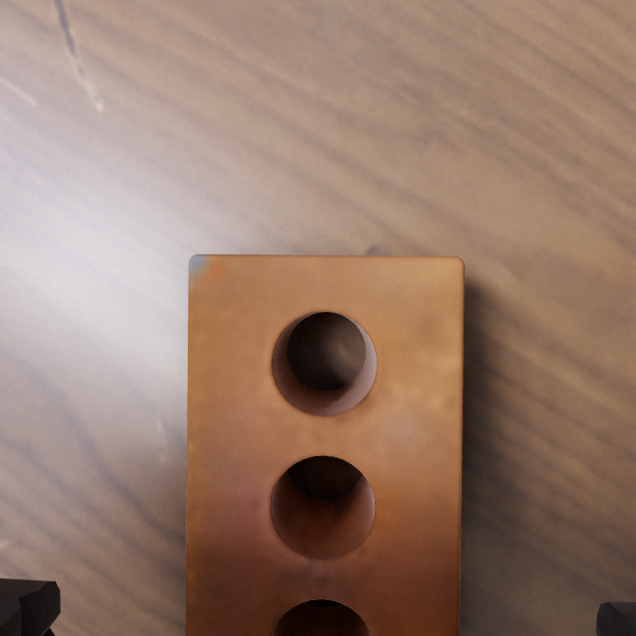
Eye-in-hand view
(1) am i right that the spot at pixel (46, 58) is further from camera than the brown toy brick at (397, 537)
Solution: Yes
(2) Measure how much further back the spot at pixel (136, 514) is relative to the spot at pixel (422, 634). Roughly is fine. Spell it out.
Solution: Four centimetres
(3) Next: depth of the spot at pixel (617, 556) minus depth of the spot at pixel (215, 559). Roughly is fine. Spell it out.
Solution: Four centimetres
